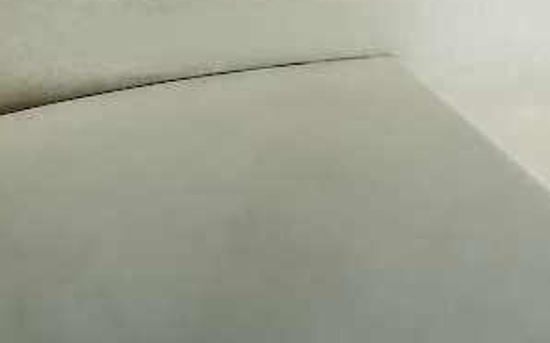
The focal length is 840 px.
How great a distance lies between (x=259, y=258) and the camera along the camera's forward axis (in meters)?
0.27

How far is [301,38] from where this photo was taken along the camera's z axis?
3.113 feet

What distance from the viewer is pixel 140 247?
0.978 ft

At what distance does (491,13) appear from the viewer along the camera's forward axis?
36.74 inches

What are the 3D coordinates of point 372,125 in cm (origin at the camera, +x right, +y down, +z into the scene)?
(5.8, -2.7, 49.2)

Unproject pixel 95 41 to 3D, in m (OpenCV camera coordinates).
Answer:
(-0.203, -0.148, 0.961)

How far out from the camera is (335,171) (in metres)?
0.38

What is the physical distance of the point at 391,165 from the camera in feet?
1.25

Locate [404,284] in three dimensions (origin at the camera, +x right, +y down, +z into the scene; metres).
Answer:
(0.036, 0.031, 0.231)

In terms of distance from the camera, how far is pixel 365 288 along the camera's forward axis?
231 millimetres

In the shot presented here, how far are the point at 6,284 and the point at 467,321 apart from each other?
15.4 cm

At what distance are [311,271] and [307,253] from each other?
18 millimetres

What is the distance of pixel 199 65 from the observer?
96.1 cm

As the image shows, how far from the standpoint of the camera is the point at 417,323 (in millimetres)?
204

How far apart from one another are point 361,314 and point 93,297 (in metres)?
0.09

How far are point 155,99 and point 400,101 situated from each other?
11.30 inches
